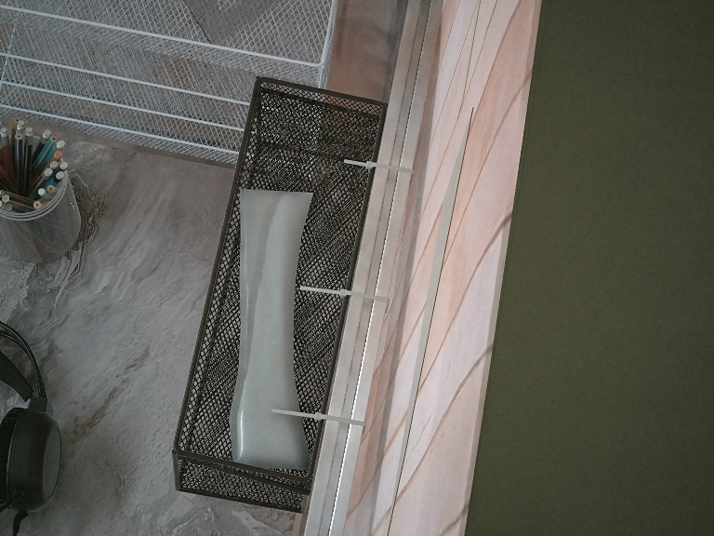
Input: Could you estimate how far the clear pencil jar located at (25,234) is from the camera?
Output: about 5.5 feet
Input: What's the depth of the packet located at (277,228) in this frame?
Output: about 4.6 feet
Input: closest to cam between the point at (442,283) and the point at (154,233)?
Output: the point at (442,283)
